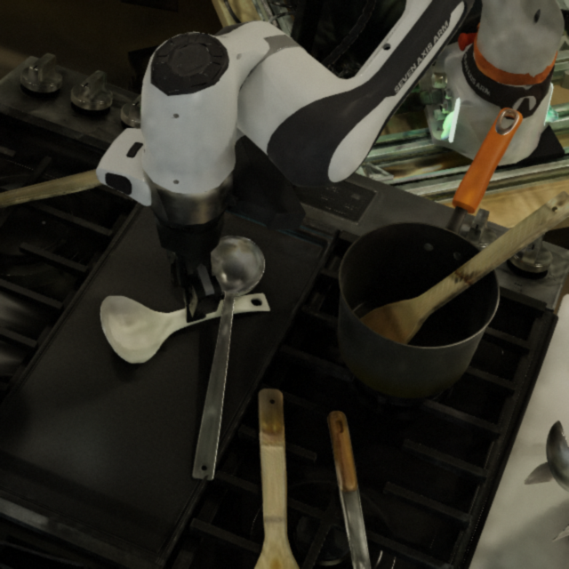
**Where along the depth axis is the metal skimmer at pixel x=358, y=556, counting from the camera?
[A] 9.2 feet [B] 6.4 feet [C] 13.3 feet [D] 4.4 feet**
D

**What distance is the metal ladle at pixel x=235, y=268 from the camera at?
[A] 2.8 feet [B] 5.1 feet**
B

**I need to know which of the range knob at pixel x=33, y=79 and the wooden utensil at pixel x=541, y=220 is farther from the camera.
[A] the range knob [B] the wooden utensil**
A

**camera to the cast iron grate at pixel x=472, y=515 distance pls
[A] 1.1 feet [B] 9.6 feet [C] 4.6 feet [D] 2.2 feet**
C

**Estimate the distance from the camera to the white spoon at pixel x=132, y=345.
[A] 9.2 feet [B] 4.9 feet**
B

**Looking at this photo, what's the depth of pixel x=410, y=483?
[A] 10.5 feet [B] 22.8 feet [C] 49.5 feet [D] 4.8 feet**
D

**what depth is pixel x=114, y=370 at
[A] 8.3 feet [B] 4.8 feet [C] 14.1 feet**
B

